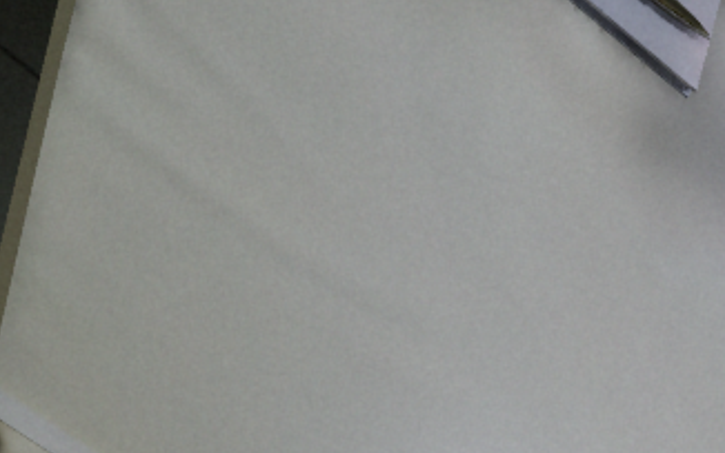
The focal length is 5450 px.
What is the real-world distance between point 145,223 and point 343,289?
0.166 meters

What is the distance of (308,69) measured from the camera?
142.24 inches

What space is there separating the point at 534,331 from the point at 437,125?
160mm

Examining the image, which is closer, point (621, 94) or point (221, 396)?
point (221, 396)

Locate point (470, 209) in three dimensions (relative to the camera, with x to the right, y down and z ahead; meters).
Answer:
(0.072, -0.011, 3.655)

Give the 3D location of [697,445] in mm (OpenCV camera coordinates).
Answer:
(227, 148, 3691)

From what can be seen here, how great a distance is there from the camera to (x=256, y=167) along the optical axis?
3519mm

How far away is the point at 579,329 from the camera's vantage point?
3.668 m

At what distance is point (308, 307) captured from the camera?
11.411 feet

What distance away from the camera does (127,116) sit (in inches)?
136.03

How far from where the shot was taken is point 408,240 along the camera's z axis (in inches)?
141.29

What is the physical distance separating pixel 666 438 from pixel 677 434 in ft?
0.047

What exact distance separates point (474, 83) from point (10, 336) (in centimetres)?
57.6

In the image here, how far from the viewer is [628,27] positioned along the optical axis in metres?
3.882

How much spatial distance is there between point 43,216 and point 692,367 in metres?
0.583

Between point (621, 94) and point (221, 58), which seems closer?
point (221, 58)

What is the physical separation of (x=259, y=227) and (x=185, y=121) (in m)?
0.083

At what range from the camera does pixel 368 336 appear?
137.99 inches

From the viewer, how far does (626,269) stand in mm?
3742

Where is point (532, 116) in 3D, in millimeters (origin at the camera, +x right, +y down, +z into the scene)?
(117, -76, 3763)
